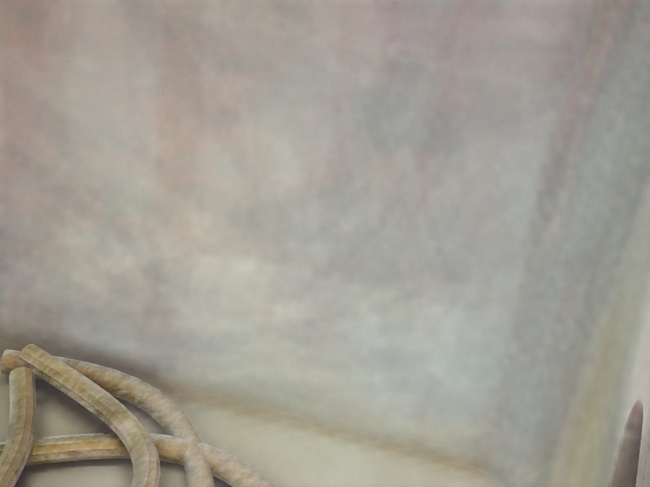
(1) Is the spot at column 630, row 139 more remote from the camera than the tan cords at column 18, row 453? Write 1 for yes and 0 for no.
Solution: 0
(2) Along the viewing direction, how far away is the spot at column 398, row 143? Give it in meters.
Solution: 0.269 metres
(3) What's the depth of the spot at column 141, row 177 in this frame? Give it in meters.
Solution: 0.294 metres
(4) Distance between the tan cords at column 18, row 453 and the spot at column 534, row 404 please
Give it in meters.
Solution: 0.119 metres
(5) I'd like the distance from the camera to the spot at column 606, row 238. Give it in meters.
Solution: 0.259 metres
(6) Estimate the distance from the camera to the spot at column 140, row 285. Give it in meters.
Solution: 0.313 metres
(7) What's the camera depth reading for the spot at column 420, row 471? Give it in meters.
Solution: 0.316 metres
